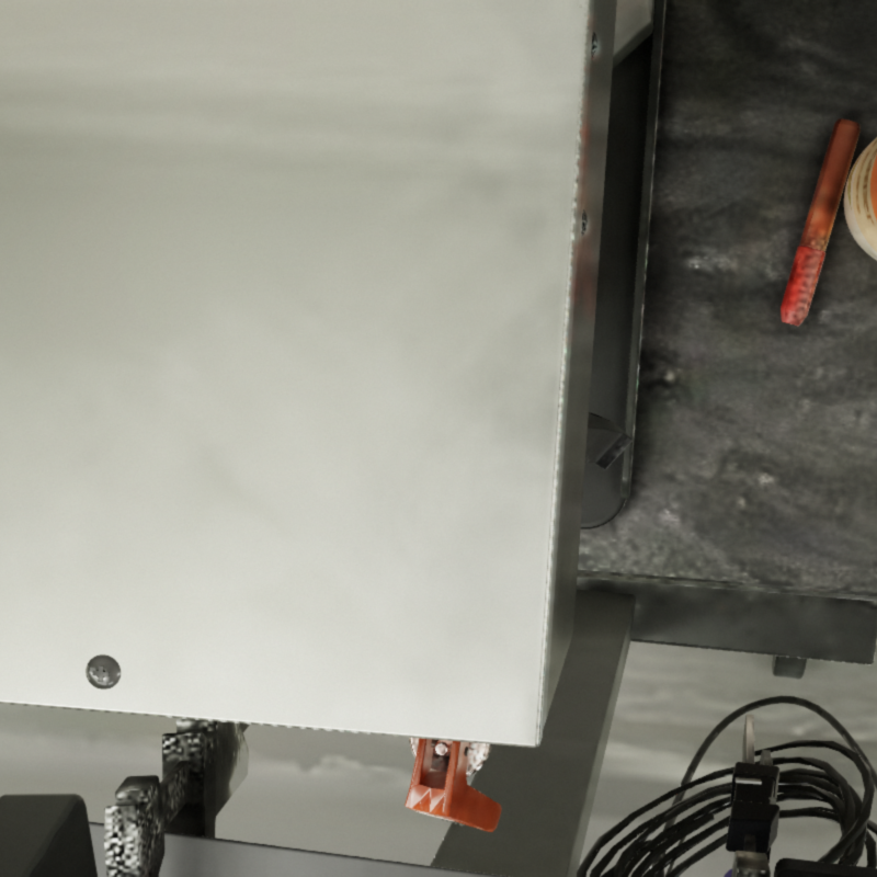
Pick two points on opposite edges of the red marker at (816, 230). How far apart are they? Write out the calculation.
True size ≈ 11.0 cm
Edges: (790, 324), (848, 119)
Size in the image = sqrt((848 - 790)^2 + (324 - 119)^2) = 213 px
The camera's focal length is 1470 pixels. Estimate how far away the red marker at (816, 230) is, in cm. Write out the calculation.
Distance = focal length * true size / size in the image = 1470 * 11.0 / 213 = 75.9 cm
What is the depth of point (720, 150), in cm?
78.3
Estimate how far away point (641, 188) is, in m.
0.775
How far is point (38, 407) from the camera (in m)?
0.355
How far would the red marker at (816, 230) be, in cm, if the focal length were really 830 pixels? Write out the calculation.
Distance = focal length * true size / size in the image = 830 * 11.0 / 213 = 42.9 cm
